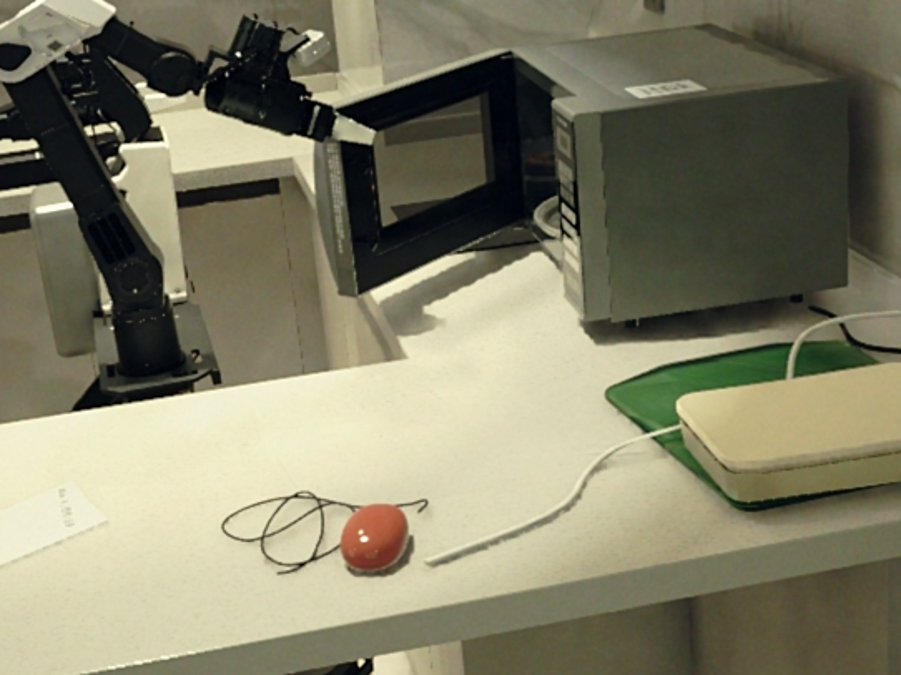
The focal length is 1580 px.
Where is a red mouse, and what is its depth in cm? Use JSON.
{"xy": [386, 526], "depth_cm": 145.7}
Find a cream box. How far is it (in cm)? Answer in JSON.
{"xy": [740, 438], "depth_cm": 150.5}
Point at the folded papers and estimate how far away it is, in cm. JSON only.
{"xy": [49, 514], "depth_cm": 161.2}
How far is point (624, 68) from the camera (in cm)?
206.8
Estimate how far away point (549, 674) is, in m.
2.077
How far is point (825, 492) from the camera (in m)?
1.489
